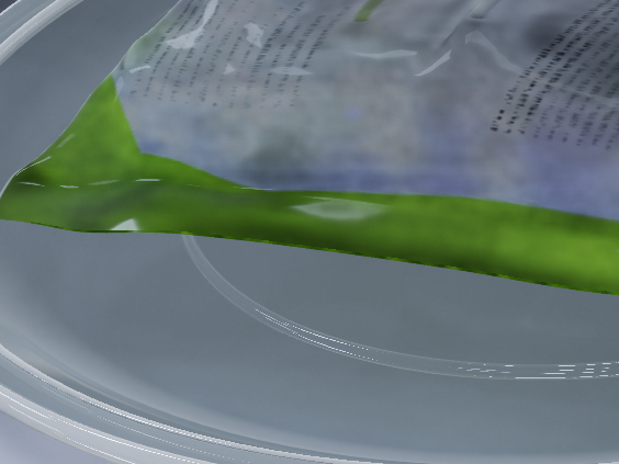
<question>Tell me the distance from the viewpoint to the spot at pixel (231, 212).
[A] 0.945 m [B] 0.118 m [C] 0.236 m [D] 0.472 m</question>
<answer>D</answer>
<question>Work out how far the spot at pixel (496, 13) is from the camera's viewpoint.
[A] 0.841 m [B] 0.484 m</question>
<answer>B</answer>
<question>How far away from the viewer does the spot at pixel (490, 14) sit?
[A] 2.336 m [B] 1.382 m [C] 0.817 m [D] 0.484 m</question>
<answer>D</answer>
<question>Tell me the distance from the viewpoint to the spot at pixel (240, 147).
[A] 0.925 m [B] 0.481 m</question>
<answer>B</answer>
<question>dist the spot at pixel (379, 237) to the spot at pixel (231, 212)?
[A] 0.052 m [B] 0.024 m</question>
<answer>B</answer>
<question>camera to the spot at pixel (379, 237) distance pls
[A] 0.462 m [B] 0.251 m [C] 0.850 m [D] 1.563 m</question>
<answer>A</answer>
